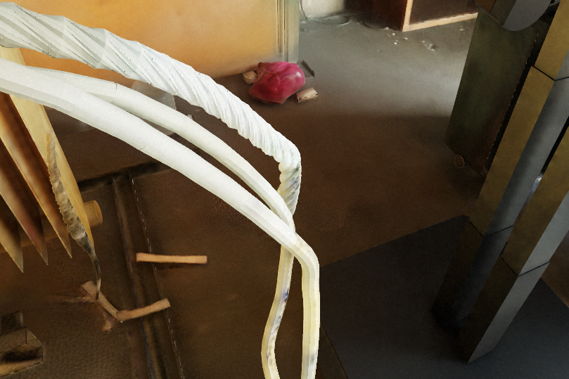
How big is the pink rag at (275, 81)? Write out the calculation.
Physical size ≈ 22.2 cm
Opposite edges: (258, 76), (300, 89)
Apparent size = √((300 - 258)² + (89 - 76)²) = 44 px
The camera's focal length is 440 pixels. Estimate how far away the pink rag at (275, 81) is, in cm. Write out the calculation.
Depth = focal length · physical size / apparent size = 440 · 22.2 / 44 = 222.0 cm
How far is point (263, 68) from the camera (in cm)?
224.9
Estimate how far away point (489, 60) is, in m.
1.44
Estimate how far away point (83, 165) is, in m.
1.65
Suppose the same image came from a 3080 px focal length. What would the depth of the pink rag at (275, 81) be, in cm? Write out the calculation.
Depth = focal length · physical size / apparent size = 3080 · 22.2 / 44 = 1554.0 cm
